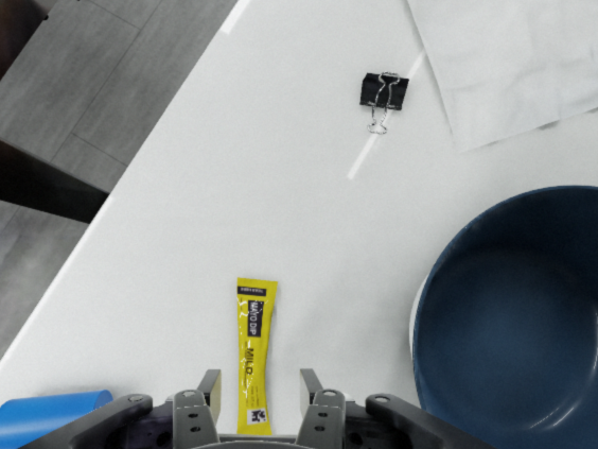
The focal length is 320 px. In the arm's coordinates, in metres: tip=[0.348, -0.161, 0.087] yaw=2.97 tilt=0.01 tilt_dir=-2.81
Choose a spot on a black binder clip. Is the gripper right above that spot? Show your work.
Black binder clip: at (382, 97)
Spot straight below the gripper: (260, 364)
Gap right in the image: about 0.088 m
Gap up in the image: about 0.189 m
Image right, in the arm's axes = (cos(yaw), sin(yaw)) = (cos(2.97), sin(2.97)) = (-0.985, 0.171)
Image up, in the arm's axes = (-sin(yaw), cos(yaw)) = (-0.171, -0.985)
Move = gap right * image right + gap up * image up = 0.088 * (-0.985, 0.171) + 0.189 * (-0.171, -0.985) = (-0.119, -0.171) m
New position = tip + move = (0.348, -0.161) + (-0.119, -0.171) = (0.229, -0.332) m
Length of the move = sqrt((-0.119)^2 + (-0.171)^2) = 0.208 m
Lined up (within 0.02 m)? 0.208 >= 0.02, so no
